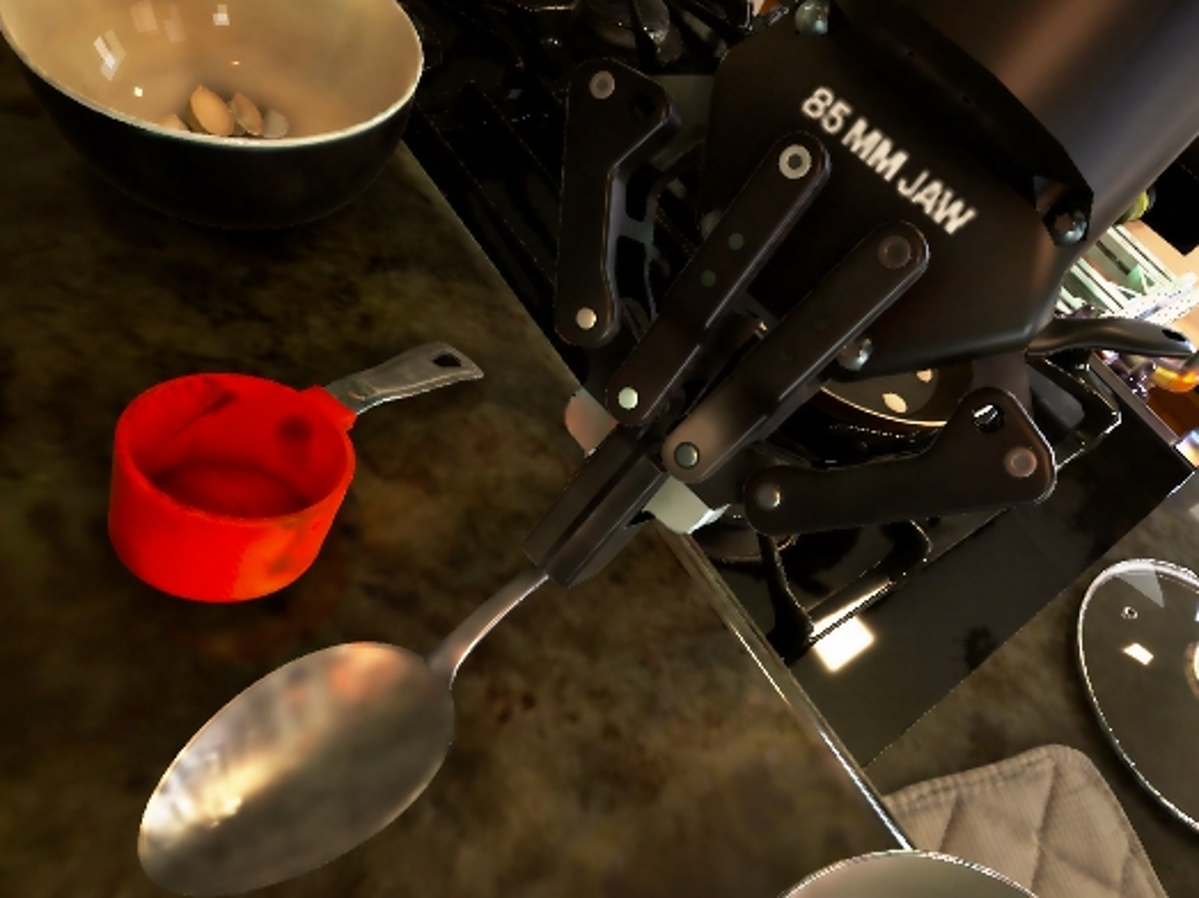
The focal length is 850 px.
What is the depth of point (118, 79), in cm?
28.8
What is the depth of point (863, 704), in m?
0.468
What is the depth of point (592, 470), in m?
0.183
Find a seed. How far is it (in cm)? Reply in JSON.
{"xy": [216, 124], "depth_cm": 30.0}
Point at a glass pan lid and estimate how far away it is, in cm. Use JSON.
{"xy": [1179, 644], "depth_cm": 54.7}
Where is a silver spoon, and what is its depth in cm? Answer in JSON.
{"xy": [319, 775], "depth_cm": 16.7}
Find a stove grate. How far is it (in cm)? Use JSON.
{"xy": [544, 44], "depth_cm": 68.1}
